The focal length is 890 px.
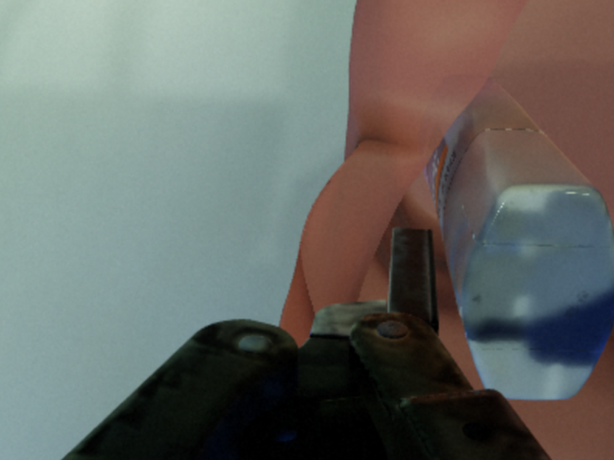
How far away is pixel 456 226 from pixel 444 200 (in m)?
0.025

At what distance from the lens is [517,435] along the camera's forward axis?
0.301 ft

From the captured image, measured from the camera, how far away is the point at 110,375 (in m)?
0.324

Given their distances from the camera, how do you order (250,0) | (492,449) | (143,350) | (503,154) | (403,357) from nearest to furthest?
1. (492,449)
2. (403,357)
3. (503,154)
4. (250,0)
5. (143,350)

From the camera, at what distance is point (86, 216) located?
302 millimetres

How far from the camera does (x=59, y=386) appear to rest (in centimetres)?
32.8

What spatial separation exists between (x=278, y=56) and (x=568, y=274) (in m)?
0.139

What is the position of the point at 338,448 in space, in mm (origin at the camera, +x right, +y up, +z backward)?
(4, -29, -118)

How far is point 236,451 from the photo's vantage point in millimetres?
109

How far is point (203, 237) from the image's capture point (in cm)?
30.1

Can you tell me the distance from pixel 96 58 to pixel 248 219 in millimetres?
70

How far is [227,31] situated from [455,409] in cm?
20.0

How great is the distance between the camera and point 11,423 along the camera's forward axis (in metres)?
0.336

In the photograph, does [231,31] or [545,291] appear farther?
[231,31]

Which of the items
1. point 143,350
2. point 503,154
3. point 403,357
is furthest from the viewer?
point 143,350

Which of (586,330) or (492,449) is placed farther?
(586,330)

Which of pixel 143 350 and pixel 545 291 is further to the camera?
pixel 143 350

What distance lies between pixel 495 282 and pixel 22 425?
227mm

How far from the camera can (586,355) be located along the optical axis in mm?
172

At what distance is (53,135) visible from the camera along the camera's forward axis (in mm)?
293

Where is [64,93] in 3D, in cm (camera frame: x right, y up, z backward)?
(-7.7, 4.4, -28.7)

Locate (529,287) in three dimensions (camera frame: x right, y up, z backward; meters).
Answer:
(0.042, -0.011, -0.167)

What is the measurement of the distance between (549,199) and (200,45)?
0.149m
